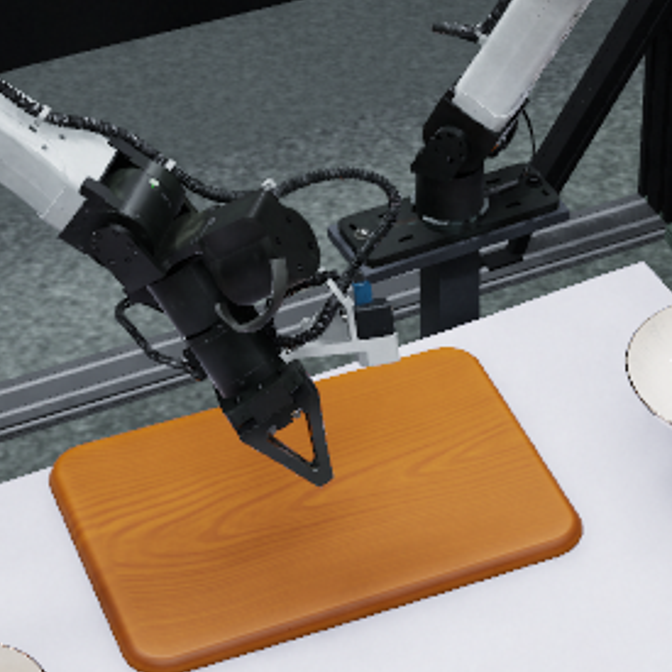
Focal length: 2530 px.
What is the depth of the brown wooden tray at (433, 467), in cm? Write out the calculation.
Actual size: about 37.3 cm
Edge pixels: (85, 573), (528, 437)
Size in pixels = sqrt((528 - 85)^2 + (573 - 437)^2) = 463 px
Depth = focal length * actual size / size in pixels = 2530 * 37.3 / 463 = 203.8 cm
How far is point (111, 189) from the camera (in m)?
1.826
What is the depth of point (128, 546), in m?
1.973
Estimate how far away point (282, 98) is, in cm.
359.0
